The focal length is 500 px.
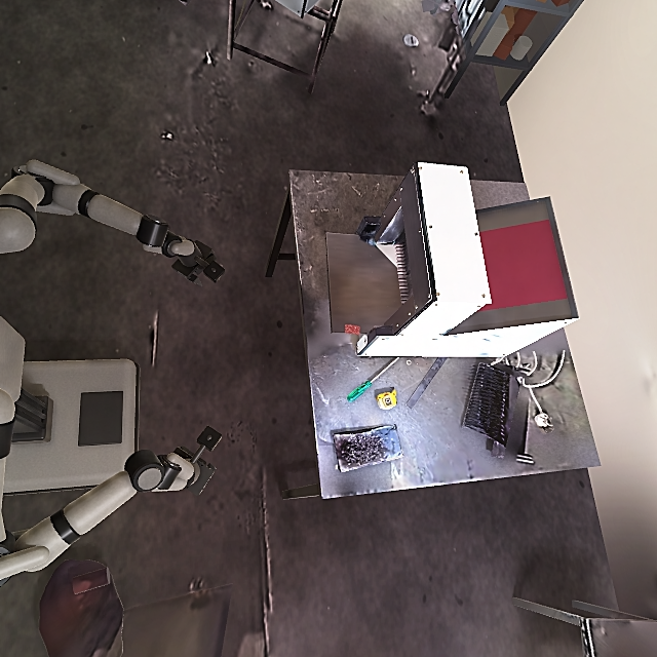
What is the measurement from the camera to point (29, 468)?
70.39 inches

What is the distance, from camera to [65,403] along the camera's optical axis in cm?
188.4

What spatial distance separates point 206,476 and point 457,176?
3.182 feet

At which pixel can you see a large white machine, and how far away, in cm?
(488, 258), 150.0 cm

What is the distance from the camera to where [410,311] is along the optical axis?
1300mm

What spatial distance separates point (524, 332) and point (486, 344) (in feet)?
0.43

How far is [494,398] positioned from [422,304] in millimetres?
560

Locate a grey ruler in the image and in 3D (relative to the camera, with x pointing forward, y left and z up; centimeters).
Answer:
[421,387], at (159.6, -29.4, -18.7)

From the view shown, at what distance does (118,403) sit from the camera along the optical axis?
1921mm

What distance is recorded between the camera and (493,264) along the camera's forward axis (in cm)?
149.0

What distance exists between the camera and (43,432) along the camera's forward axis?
1.76 m

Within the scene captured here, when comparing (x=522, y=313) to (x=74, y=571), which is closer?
(x=522, y=313)

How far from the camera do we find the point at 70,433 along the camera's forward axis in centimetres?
185.5

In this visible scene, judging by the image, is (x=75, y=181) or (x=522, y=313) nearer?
(x=75, y=181)

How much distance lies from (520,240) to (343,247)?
52.6 centimetres

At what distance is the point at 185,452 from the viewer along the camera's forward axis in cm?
114.1

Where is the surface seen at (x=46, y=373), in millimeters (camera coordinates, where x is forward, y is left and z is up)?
(1905, 1064, -169)

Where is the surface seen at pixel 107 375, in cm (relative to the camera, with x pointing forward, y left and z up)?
(195.3, 85.7, -18.1)

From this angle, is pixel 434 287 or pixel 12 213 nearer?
pixel 12 213
